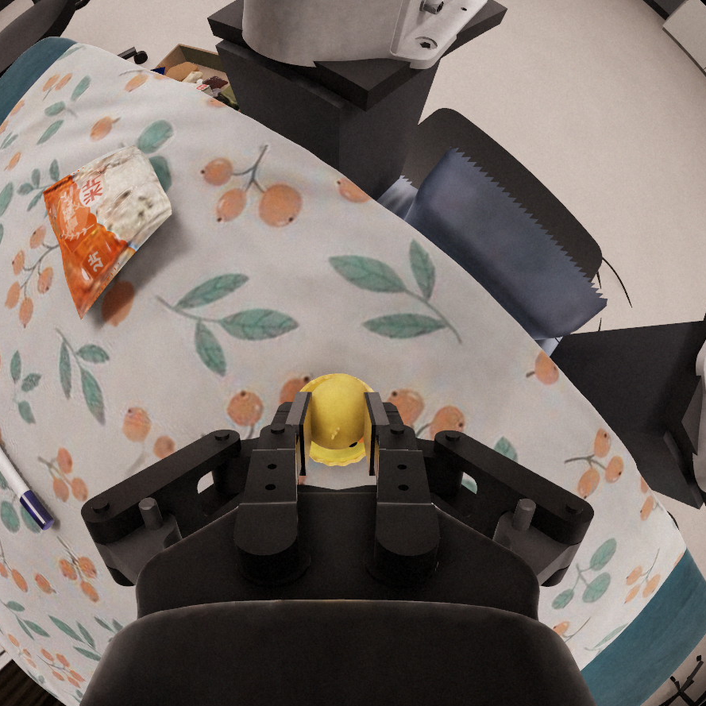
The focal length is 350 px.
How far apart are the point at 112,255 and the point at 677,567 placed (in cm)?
57.5

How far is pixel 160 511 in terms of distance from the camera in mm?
76

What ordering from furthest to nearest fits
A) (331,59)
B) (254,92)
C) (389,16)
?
(254,92) → (331,59) → (389,16)

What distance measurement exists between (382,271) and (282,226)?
6.5cm

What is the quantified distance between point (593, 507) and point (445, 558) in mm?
221

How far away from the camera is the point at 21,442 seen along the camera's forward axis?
7.18 inches

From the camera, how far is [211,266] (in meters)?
0.193

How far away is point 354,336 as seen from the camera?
19.1cm

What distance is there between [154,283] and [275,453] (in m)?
0.157

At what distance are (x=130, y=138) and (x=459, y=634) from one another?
306 mm

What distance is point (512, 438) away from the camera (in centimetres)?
19.7

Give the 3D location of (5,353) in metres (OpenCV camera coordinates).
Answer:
(-0.281, -0.002, 0.182)

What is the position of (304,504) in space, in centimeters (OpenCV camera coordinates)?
(-1.2, 3.6, 7.8)

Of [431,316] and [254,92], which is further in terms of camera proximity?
[254,92]

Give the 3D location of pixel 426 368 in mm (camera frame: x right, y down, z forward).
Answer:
(41, 8, 193)

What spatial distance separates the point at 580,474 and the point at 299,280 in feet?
0.739

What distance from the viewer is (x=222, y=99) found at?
0.629 metres

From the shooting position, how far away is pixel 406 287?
19.1 cm

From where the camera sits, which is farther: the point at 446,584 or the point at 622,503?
the point at 622,503

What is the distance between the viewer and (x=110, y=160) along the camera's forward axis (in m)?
0.173

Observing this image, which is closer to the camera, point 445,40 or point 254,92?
point 445,40

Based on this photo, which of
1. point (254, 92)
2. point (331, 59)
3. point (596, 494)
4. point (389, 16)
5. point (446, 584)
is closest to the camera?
point (446, 584)

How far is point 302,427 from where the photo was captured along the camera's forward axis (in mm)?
121
